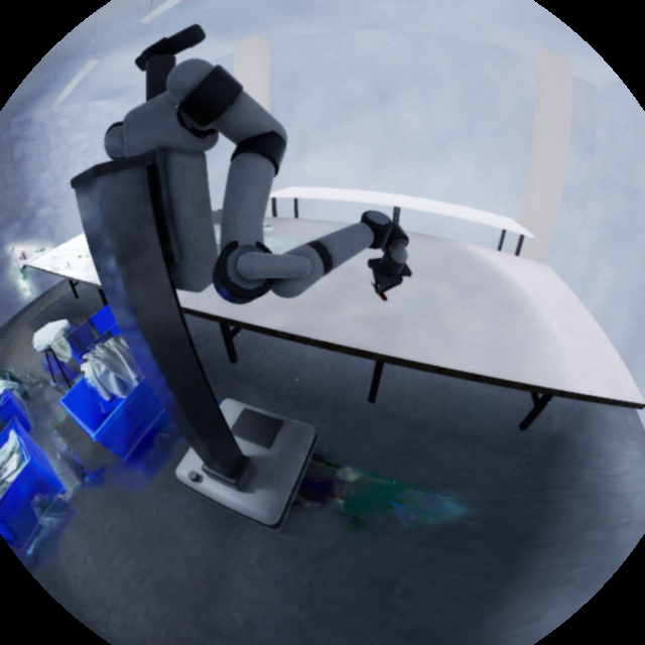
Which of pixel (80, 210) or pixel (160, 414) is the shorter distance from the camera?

Pixel (80, 210)

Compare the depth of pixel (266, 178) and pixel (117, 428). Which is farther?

Pixel (117, 428)

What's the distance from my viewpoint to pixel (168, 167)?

~34.5 centimetres

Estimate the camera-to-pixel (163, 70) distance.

~25.9 centimetres

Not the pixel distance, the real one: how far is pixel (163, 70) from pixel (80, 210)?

~29.4 centimetres

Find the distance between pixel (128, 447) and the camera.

~101.8 centimetres

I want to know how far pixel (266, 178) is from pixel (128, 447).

~143.4 centimetres

